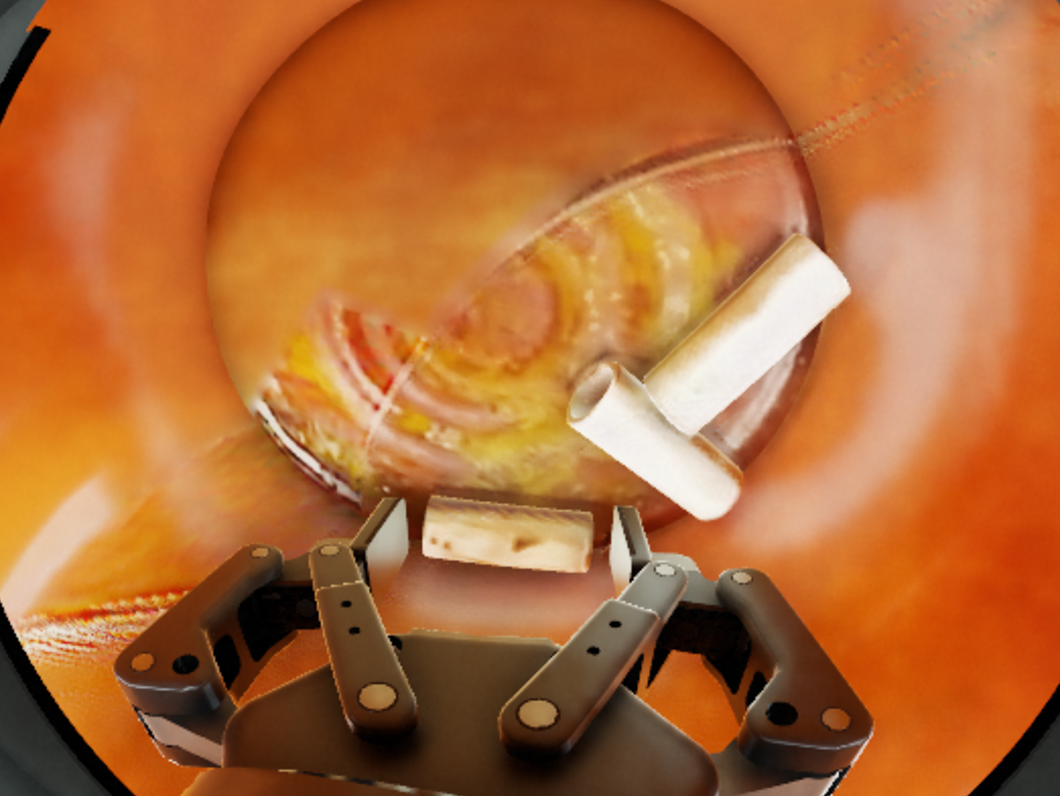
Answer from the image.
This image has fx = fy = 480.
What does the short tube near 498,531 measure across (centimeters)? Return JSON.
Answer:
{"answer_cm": 2.1}
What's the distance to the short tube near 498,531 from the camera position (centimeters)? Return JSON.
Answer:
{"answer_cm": 15.7}
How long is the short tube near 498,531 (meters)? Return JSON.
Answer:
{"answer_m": 0.057}
